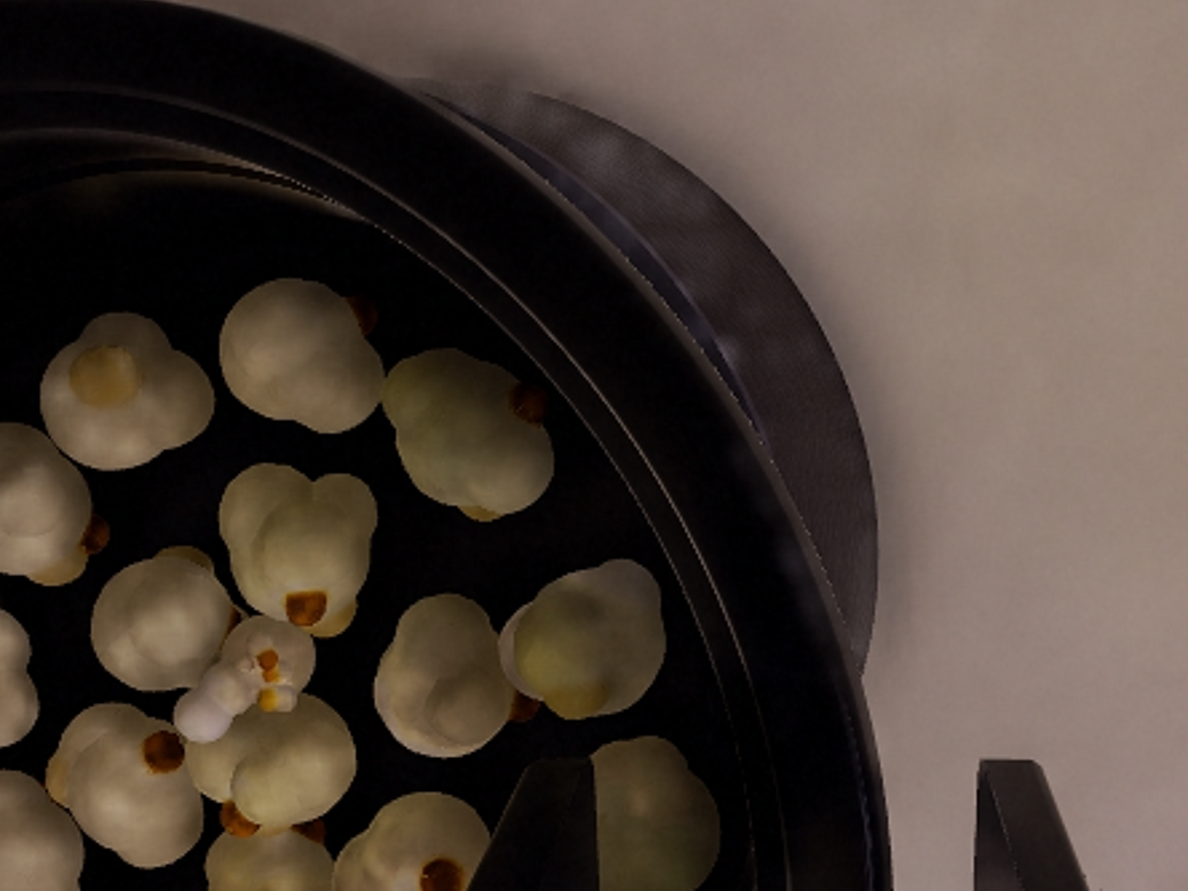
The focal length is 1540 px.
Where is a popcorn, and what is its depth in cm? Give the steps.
Location: (108, 755)
Edges: (72, 721), (194, 843)
Size in the image = sqrt((194 - 72)^2 + (843 - 721)^2) = 173 px
Physical size ≈ 2.4 cm
Distance = focal length * physical size / size in the image = 1540 * 2.4 / 173 = 21.4 cm
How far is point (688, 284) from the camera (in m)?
0.202
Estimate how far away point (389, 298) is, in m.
0.205
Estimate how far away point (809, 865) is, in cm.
14.8
